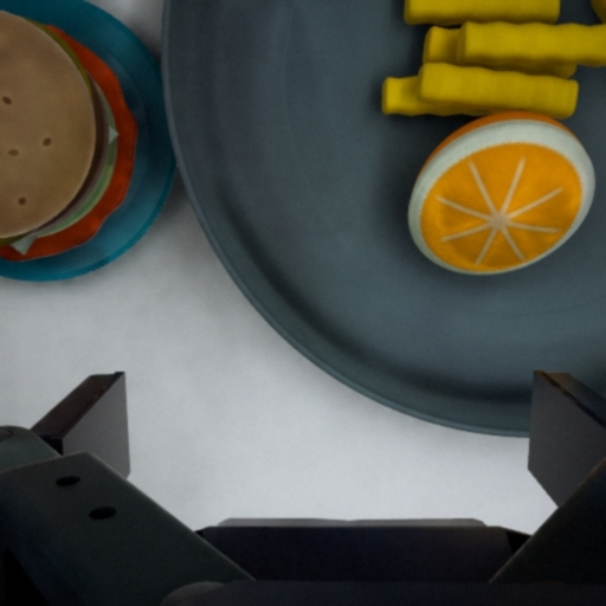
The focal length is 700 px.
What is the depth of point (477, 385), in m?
0.26
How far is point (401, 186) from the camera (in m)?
0.26
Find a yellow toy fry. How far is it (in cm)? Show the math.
Pixel: (526, 40)
Edge pixels: (531, 22), (531, 64)
Size in pixels = 64 - 22 = 42 px
True size ~ 1.3 cm
Distance from the camera = focal length * true size / size in pixels = 700 * 1.3 / 42 = 21.7 cm
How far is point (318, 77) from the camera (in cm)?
25.3
